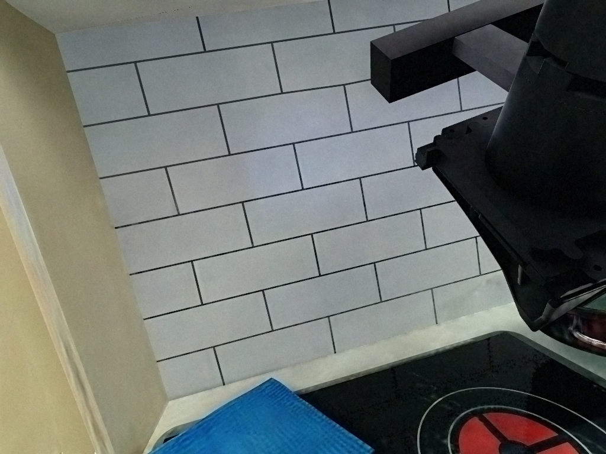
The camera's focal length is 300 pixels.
Q: is point (x=456, y=156) further away than 8.1 cm from cam
a. Yes
b. No
A: a. Yes
Q: Which one is more distant from the lens: point (x=95, y=355) or point (x=192, y=162)?
a. point (x=95, y=355)
b. point (x=192, y=162)
A: b. point (x=192, y=162)
Q: Between point (x=110, y=362) and point (x=571, y=302), which is further from where the shot was taken?
a. point (x=110, y=362)
b. point (x=571, y=302)
A: a. point (x=110, y=362)
Q: What depth would a depth sensor at the camera report for point (x=602, y=253)?
a. 5 cm
b. 11 cm
c. 7 cm
A: b. 11 cm
Q: What's the distance from my viewpoint to point (x=57, y=195)?
a. 163 cm
b. 77 cm
c. 37 cm
d. 17 cm
A: d. 17 cm
Q: Using depth, how far is point (x=456, y=156) from point (x=571, y=302)?
a. 37 cm
b. 8 cm
c. 17 cm
A: b. 8 cm
Q: Please estimate how far point (x=95, y=355) lies from point (x=602, y=253).
a. 25 cm
b. 14 cm
A: a. 25 cm
